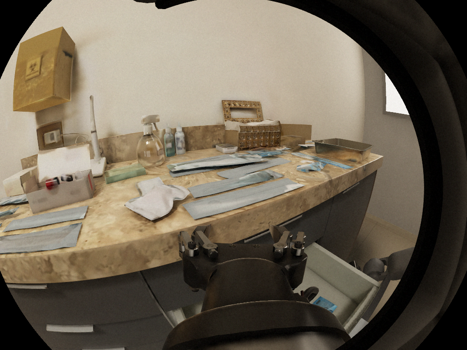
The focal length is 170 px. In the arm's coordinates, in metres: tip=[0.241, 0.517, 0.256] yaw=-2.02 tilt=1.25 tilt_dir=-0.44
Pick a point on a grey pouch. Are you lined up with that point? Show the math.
Grey pouch: pixel (235, 182)
Where the gripper would land if lowered straight down: (238, 322)
Error right in the image ≈ -0.006 m
Error up in the image ≈ 0.129 m
Image right, in the arm's axes = (cos(yaw), sin(yaw)) = (cos(-2.02), sin(-2.02)) = (-0.434, -0.901)
Image up, in the arm's axes = (-sin(yaw), cos(yaw)) = (0.901, -0.434)
Move = error right × image right + error up × image up = -0.006 × (-0.434, -0.901) + 0.129 × (0.901, -0.434) = (0.119, -0.051) m
Target = tip + move = (0.241, 0.517) + (0.119, -0.051) = (0.360, 0.466) m
Length of the move = √(0.119² + (-0.051)²) = 0.129 m
Lined up (within 0.02 m)? 0.129 ≥ 0.02, so no
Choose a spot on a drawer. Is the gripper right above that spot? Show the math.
Drawer: pixel (155, 325)
Where the gripper would land if lowered straight down: (238, 322)
Error right in the image ≈ -0.186 m
Error up in the image ≈ -0.063 m
Image right, in the arm's axes = (cos(yaw), sin(yaw)) = (cos(-2.02), sin(-2.02)) = (-0.434, -0.901)
Image up, in the arm's axes = (-sin(yaw), cos(yaw)) = (0.901, -0.434)
Move = error right × image right + error up × image up = -0.186 × (-0.434, -0.901) + (-0.063) × (0.901, -0.434) = (0.024, 0.195) m
Target = tip + move = (0.241, 0.517) + (0.024, 0.195) = (0.265, 0.712) m
Length of the move = √(0.024² + 0.195²) = 0.196 m
Lined up (within 0.02 m)? 0.196 ≥ 0.02, so no
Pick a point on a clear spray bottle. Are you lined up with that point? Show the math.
Clear spray bottle: pixel (154, 157)
Where the gripper would land if lowered straight down: (238, 322)
Error right in the image ≈ -0.240 m
Error up in the image ≈ 0.263 m
Image right, in the arm's axes = (cos(yaw), sin(yaw)) = (cos(-2.02), sin(-2.02)) = (-0.434, -0.901)
Image up, in the arm's axes = (-sin(yaw), cos(yaw)) = (0.901, -0.434)
Move = error right × image right + error up × image up = -0.240 × (-0.434, -0.901) + 0.263 × (0.901, -0.434) = (0.341, 0.102) m
Target = tip + move = (0.241, 0.517) + (0.341, 0.102) = (0.582, 0.619) m
Length of the move = √(0.341² + 0.102²) = 0.356 m
Lined up (within 0.02 m)? 0.356 ≥ 0.02, so no
